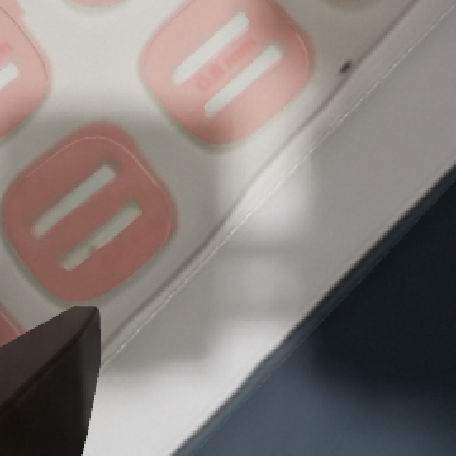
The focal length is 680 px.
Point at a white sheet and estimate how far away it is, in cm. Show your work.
Location: (133, 438)
Edges: (350, 110), (439, 196)
Span in pixels = sqrt((439 - 350)**2 + (196 - 110)**2) = 124 px
True span ~ 3.4 cm
Depth = focal length * true span / span in pixels = 680 * 3.4 / 124 = 18.6 cm
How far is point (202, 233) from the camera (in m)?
0.18
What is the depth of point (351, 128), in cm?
18.9
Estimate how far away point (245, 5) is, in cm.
18.7
